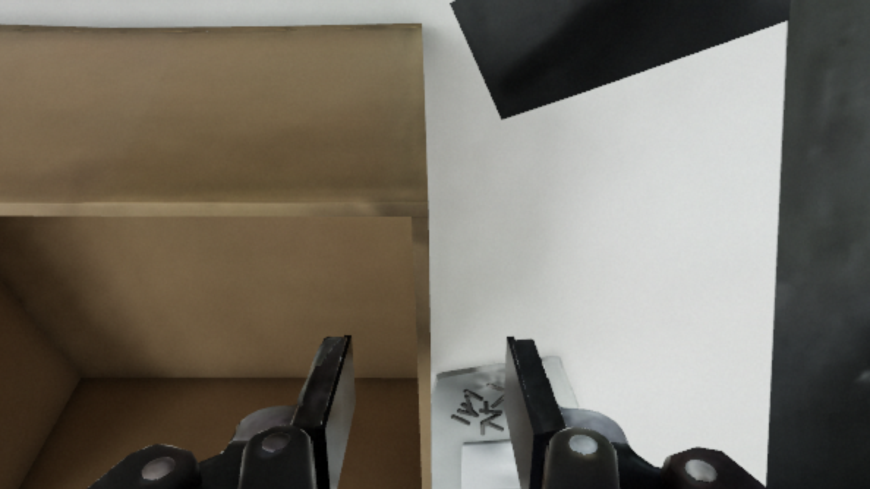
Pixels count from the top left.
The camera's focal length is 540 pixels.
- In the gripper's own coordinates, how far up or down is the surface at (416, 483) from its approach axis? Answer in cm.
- Down 15.1 cm
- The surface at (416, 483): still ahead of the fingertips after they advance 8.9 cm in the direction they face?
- Yes
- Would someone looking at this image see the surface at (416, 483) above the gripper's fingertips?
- No
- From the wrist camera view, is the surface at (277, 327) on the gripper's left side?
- Yes
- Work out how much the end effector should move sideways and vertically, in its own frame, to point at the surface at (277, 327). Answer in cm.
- Left 9.1 cm; down 7.6 cm
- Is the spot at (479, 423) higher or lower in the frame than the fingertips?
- Lower
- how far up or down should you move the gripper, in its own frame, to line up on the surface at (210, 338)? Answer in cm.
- Down 8.7 cm
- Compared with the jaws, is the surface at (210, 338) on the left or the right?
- Left
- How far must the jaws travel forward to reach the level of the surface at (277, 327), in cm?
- Approx. 16.3 cm
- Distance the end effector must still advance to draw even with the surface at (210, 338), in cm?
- Approx. 16.7 cm
